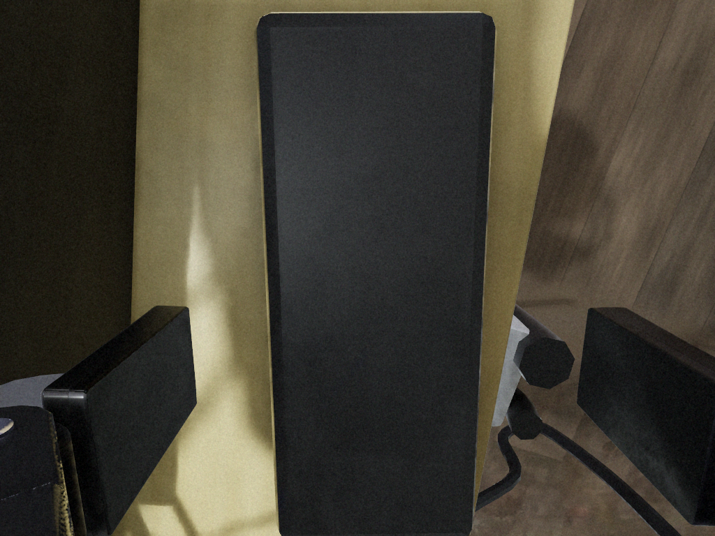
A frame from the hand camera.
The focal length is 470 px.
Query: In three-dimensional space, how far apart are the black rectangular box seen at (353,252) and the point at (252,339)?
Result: About 6.3 cm.
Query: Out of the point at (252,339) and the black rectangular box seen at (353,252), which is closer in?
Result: That's the black rectangular box seen at (353,252).
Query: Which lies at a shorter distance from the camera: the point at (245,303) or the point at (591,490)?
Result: Going with the point at (245,303).
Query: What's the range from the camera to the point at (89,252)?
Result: Somewhere near 13.4 cm.
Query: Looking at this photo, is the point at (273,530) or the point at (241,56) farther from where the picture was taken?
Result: The point at (273,530), by depth.
